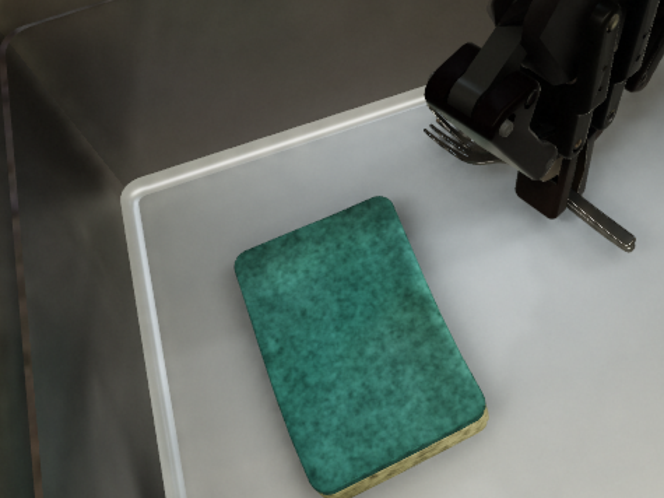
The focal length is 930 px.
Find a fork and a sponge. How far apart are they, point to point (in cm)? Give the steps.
Fork: pixel (617, 235), depth ~ 35.3 cm
Sponge: pixel (352, 376), depth ~ 34.9 cm
Gap across the image ~ 11.4 cm
Depth gap = 35.3 - 34.9 = 0.4 cm
Straight-line distance = sqrt(gap across the image**2 + depth gap**2) = sqrt(11.4**2 + 0.4**2) = 11.4 cm
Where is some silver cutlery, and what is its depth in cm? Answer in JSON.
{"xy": [478, 158], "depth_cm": 38.0}
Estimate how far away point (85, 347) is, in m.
0.322
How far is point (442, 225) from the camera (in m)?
0.400
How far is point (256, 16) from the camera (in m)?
0.363
